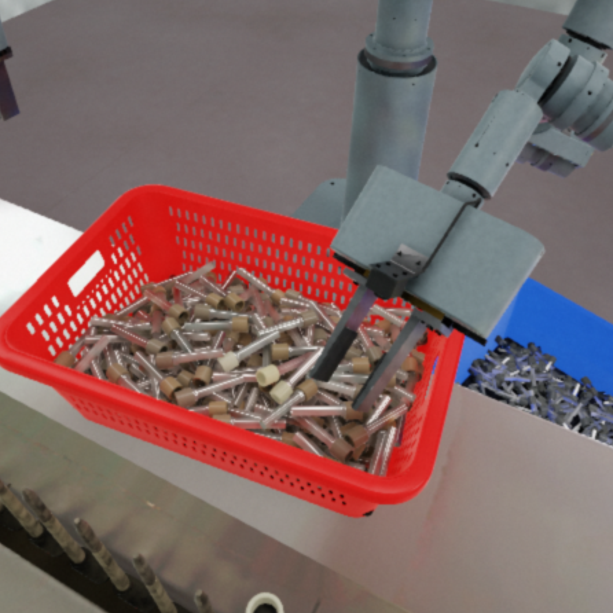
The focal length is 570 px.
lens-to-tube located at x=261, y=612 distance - 331mm.
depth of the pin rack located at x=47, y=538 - 537mm.
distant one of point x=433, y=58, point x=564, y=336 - Point x=564, y=336.
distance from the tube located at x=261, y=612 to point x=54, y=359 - 538mm.
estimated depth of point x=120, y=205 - 832mm.
